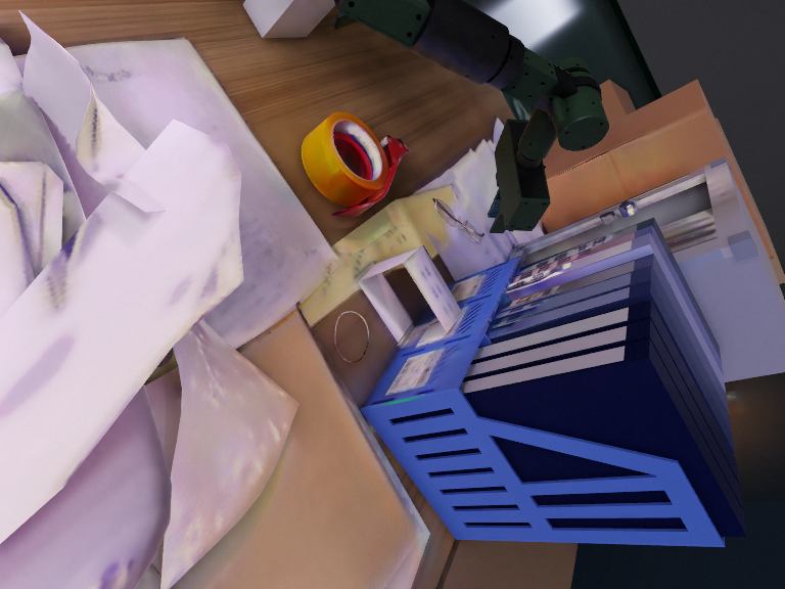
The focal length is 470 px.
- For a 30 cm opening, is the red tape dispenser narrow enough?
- yes
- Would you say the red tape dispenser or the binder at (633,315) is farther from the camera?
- the red tape dispenser
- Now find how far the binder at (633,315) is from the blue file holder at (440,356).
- 20.9 cm
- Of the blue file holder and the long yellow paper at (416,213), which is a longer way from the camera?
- the long yellow paper
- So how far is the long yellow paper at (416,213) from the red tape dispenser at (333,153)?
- 22.2 cm
